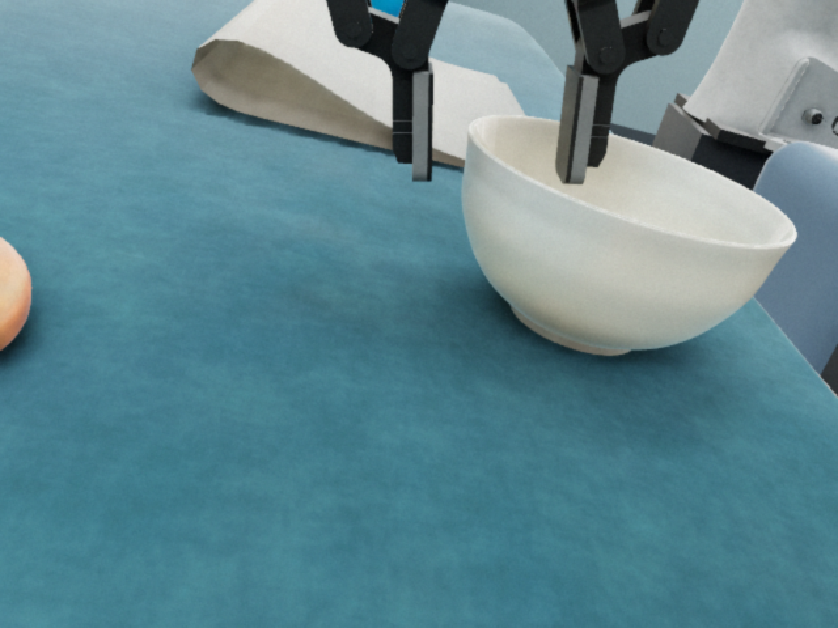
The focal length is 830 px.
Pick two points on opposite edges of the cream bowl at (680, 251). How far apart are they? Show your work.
Actual span: about 10.0 cm
Opposite edges: (461, 197), (753, 294)
Span in pixels = sqrt((753 - 461)^2 + (294 - 197)^2) = 308 px
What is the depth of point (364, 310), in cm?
28.3
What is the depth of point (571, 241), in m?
0.251
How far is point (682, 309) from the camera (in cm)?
25.9
